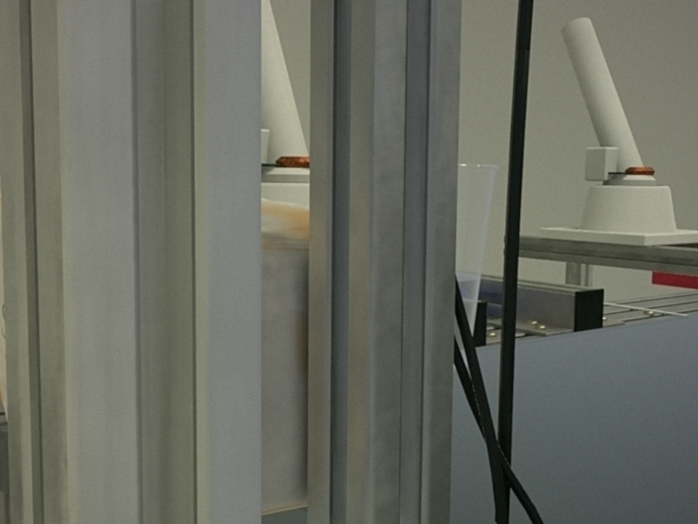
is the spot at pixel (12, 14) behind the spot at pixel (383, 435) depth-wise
Nope.

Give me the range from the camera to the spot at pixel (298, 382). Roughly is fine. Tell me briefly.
The depth of the spot at pixel (298, 382) is 24 cm.

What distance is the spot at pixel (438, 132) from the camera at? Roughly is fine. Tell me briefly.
From the viewpoint of this photo, the spot at pixel (438, 132) is 22 cm away.

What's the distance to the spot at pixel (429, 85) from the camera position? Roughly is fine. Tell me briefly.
The spot at pixel (429, 85) lies at roughly 22 cm from the camera.

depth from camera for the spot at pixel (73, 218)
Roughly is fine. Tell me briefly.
Along the camera's viewing axis, the spot at pixel (73, 218) is 14 cm out.

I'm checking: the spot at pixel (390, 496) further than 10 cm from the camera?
Yep.

